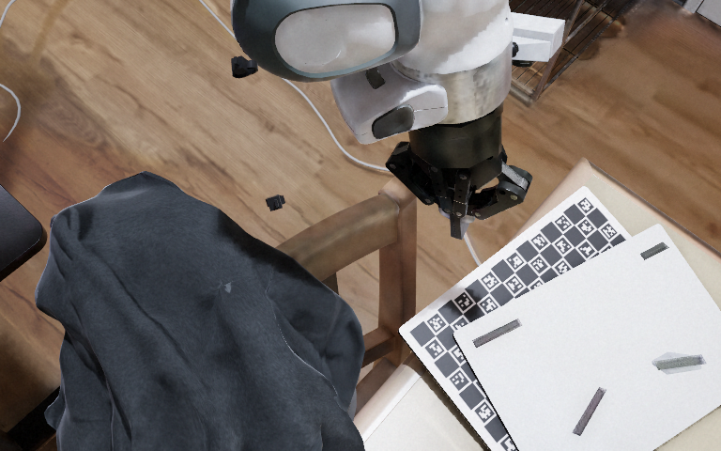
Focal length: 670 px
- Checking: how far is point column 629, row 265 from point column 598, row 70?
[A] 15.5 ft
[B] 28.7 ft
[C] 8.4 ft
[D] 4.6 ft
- [D]
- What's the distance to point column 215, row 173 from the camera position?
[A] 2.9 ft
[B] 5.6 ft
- [B]
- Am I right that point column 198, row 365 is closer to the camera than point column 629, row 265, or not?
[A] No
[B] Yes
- [B]
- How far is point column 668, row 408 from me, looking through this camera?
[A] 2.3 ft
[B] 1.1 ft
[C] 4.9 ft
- [A]
